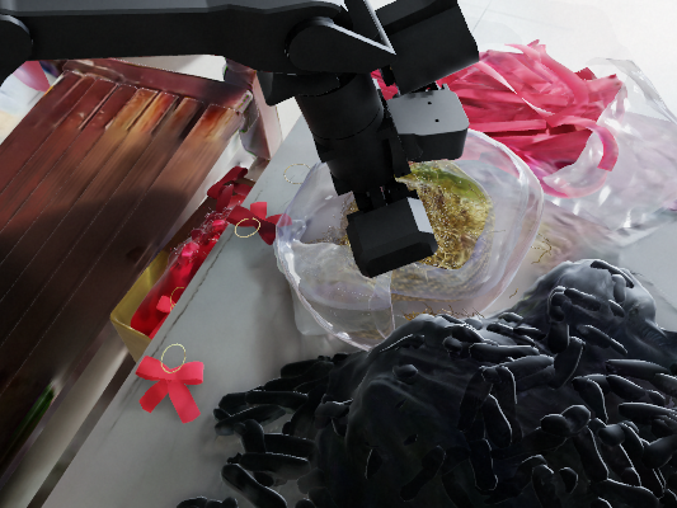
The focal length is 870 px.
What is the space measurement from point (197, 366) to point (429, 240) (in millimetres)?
266

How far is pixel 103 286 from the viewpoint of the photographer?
1.183 metres

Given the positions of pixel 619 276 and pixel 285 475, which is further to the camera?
pixel 619 276

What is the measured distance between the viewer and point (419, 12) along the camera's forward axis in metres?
0.580

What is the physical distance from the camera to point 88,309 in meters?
1.162

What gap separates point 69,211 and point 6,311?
0.182m

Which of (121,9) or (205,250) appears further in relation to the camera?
(205,250)

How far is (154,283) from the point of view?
3.946ft

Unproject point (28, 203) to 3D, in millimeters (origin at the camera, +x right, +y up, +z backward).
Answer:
(-467, 76, -1300)

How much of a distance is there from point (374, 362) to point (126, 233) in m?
0.622

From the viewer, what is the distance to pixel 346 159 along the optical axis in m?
0.645

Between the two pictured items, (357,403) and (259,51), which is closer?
(259,51)

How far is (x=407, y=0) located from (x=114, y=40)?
7.79 inches

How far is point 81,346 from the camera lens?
1.129m

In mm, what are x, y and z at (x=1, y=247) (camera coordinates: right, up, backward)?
(-489, 10, -1254)

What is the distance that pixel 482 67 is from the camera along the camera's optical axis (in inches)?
37.42

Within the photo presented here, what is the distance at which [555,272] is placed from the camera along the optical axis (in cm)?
80.3
